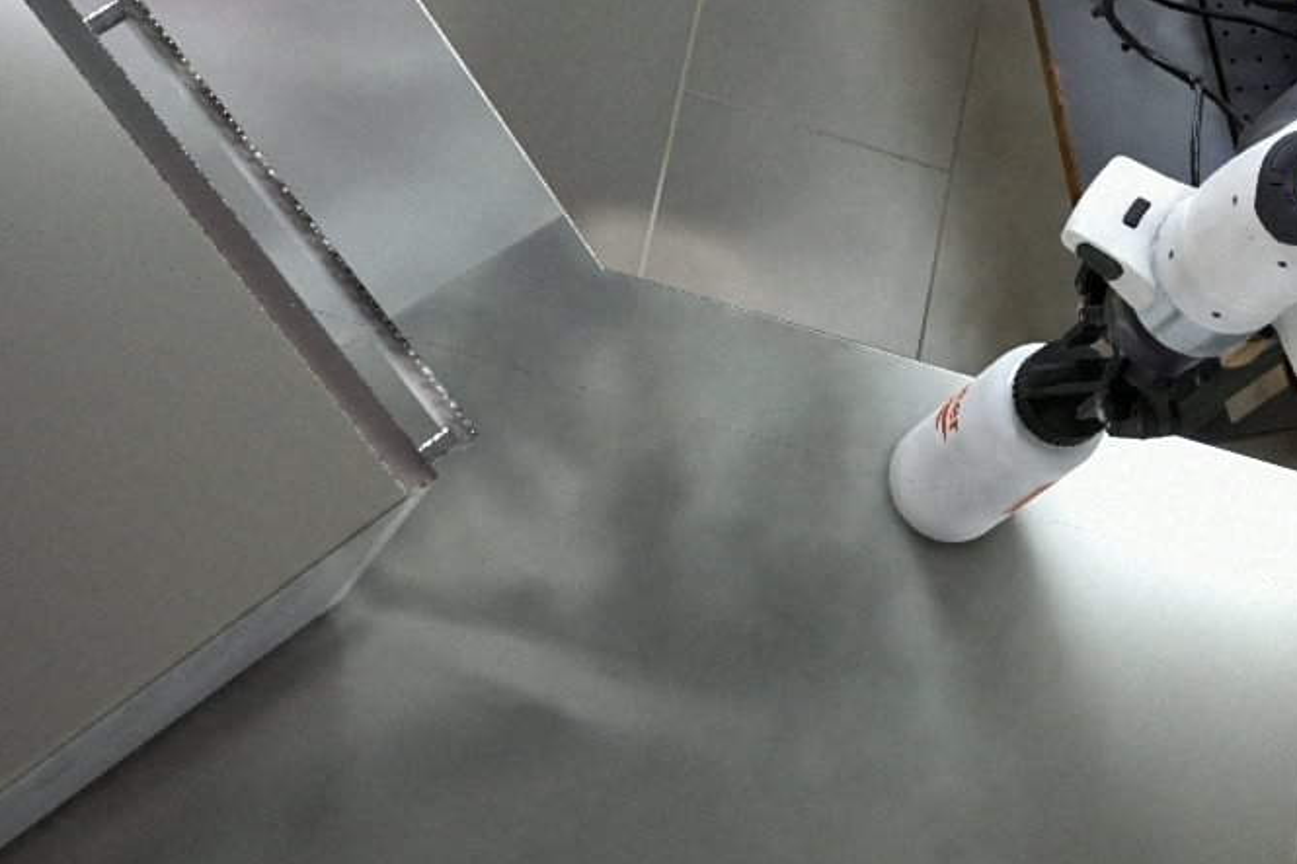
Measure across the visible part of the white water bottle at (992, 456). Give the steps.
Real size ≈ 8.9 cm
Endpoints: (951, 398), (1025, 504)
Apparent size = √((1025 − 951)² + (504 − 398)²) = 129 px
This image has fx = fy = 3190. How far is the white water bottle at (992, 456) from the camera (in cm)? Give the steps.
Distance = focal length × real size ÷ apparent size = 3190 × 8.9 ÷ 129 = 220.1 cm
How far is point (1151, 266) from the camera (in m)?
1.862
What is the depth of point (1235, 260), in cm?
178.0
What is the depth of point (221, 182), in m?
2.200
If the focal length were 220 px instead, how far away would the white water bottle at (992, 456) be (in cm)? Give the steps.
Distance = focal length × real size ÷ apparent size = 220 × 8.9 ÷ 129 = 15.2 cm
